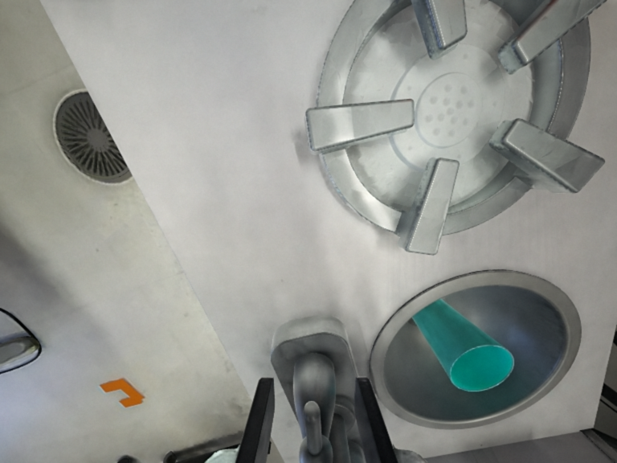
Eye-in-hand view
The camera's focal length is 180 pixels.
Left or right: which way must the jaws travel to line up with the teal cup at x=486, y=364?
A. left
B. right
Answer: B
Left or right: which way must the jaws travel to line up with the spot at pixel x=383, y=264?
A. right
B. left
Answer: A
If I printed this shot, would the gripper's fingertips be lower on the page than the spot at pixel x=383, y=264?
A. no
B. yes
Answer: B
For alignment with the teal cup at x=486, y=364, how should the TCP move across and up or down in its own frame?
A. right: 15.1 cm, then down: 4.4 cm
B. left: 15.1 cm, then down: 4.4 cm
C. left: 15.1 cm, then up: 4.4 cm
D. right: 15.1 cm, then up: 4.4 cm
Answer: A
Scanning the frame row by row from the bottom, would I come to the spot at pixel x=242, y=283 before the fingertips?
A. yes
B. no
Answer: B
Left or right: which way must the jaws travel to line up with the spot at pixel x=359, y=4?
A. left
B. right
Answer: B
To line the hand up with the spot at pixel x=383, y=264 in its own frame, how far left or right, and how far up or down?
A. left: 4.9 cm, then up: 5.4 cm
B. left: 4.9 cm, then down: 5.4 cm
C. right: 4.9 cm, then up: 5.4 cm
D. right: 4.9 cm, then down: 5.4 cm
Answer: C
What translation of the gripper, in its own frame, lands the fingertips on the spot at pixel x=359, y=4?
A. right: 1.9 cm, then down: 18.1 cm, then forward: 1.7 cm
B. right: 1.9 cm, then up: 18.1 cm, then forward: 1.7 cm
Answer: B
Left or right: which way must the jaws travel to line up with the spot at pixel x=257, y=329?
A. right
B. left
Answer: B
